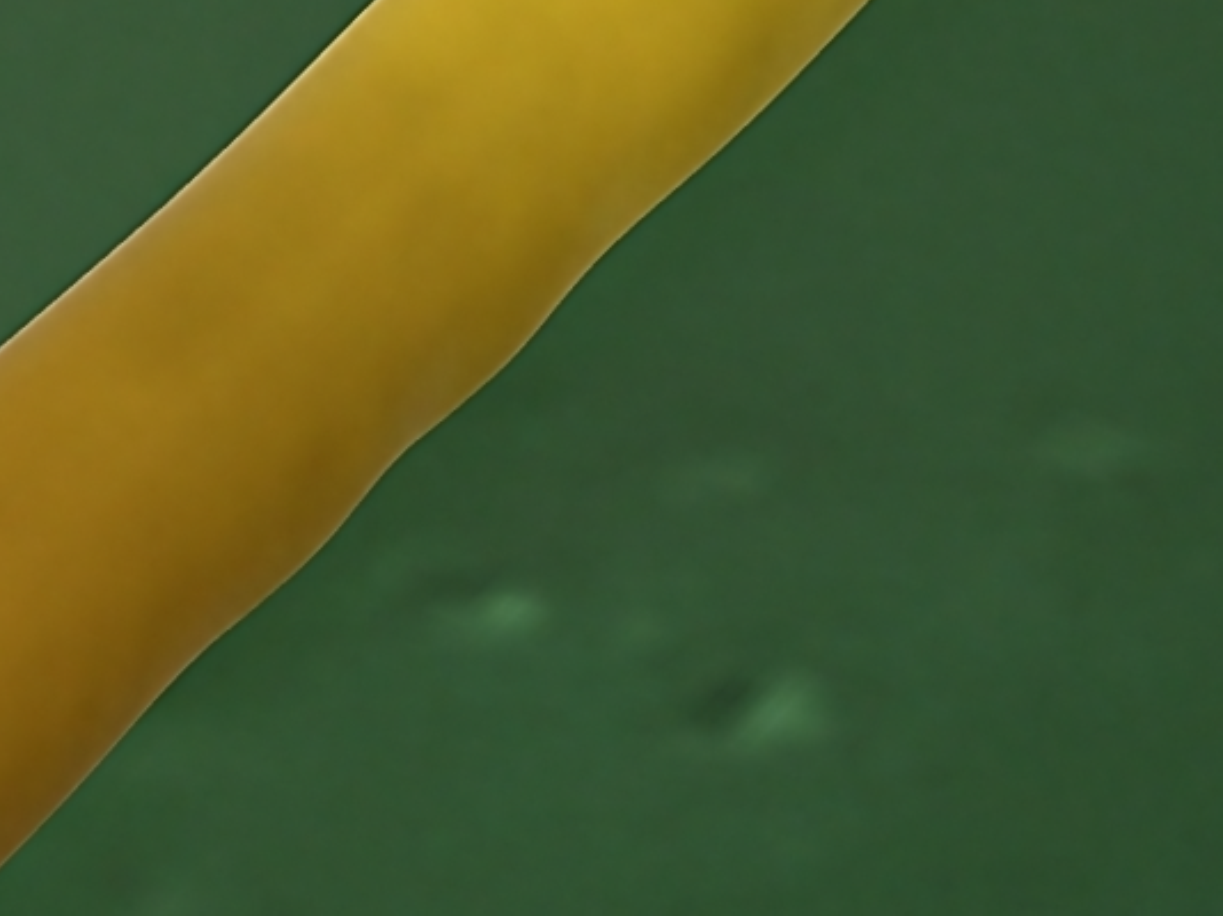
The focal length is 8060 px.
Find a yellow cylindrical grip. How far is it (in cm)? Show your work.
Position in the image: (505, 184)
Edge pixels: (254, 119), (487, 381)
Size in the image = √((487 - 254)² + (381 - 119)²) = 351 px
Physical size ≈ 3.5 cm
Depth = focal length · physical size / size in the image = 8060 · 3.5 / 351 = 80.4 cm
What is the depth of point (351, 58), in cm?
80.9
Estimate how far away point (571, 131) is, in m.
0.806
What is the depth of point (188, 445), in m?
0.762
